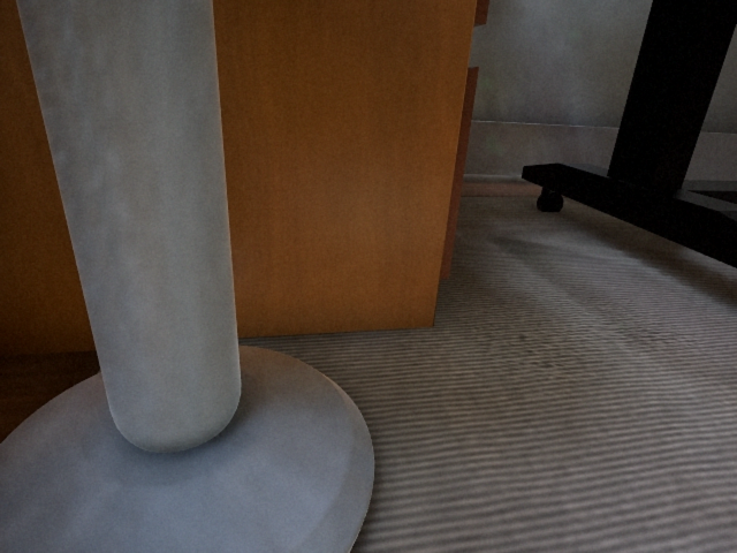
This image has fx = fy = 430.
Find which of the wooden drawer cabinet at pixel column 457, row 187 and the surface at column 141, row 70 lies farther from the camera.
the wooden drawer cabinet at pixel column 457, row 187
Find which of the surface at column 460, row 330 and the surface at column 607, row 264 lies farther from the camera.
the surface at column 607, row 264
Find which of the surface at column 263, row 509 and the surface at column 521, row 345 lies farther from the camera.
the surface at column 521, row 345
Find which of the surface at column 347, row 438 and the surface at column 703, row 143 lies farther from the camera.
the surface at column 703, row 143
